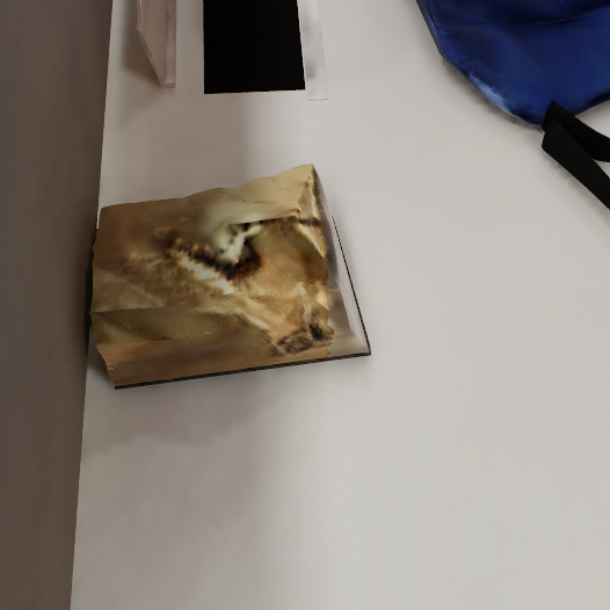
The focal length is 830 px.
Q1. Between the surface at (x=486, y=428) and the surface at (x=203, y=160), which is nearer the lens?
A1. the surface at (x=486, y=428)

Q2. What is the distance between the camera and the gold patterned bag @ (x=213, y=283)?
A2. 41.2 centimeters

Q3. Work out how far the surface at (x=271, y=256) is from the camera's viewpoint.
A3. 42.5 centimeters

